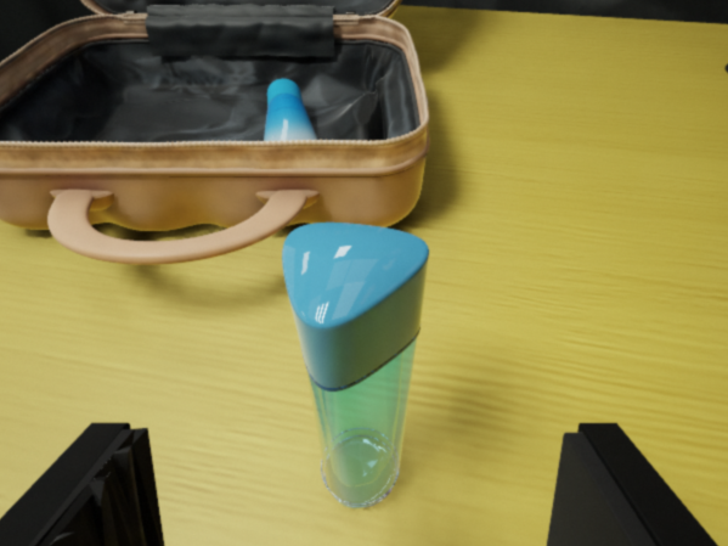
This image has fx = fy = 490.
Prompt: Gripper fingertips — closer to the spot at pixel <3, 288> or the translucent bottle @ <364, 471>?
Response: Comparing the spot at pixel <3, 288> with the translucent bottle @ <364, 471>, the fingertips are nearer to the translucent bottle @ <364, 471>.

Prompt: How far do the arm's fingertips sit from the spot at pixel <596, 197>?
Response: The gap from the gripper tips to the spot at pixel <596, 197> is around 345 mm.

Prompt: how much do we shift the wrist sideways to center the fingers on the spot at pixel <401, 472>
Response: For the fingers to line up with the spot at pixel <401, 472>, the hand should shift 16 mm right.

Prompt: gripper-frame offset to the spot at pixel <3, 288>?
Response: Measured from the fingertips in the end effector's frame, the spot at pixel <3, 288> lies 230 mm left, 41 mm down and 217 mm forward.

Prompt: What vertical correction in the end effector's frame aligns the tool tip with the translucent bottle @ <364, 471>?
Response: The up/down move of the end effector in its own frame that lines it up with the translucent bottle @ <364, 471> is 64 mm down.

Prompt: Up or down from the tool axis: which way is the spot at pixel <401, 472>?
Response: For pointing at the spot at pixel <401, 472>, the required vertical shift in gripper coordinates is down.

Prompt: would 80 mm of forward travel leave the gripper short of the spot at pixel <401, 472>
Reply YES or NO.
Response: YES

